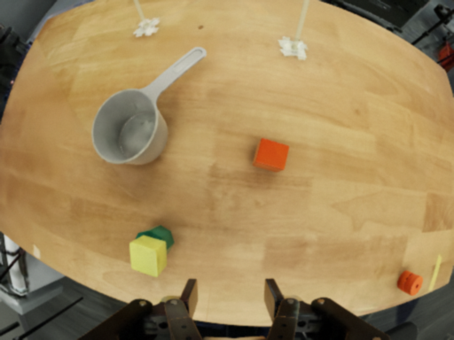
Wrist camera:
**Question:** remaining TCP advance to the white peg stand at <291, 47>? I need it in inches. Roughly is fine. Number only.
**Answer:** 3

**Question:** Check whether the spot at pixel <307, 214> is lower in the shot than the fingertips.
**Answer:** no

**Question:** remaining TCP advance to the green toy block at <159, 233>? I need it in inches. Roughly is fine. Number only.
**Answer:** 2

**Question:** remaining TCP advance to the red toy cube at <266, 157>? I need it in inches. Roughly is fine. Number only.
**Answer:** 2

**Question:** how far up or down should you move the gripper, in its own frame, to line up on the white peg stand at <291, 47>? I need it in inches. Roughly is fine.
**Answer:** up by 12

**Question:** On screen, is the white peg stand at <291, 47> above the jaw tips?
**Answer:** yes

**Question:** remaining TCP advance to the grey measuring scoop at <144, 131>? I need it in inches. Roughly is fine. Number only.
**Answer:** 3

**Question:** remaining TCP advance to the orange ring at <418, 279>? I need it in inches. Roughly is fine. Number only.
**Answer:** 2

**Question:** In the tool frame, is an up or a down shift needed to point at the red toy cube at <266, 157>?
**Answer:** up

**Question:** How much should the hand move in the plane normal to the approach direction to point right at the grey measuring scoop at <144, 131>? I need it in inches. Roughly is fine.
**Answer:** left by 4 and up by 6

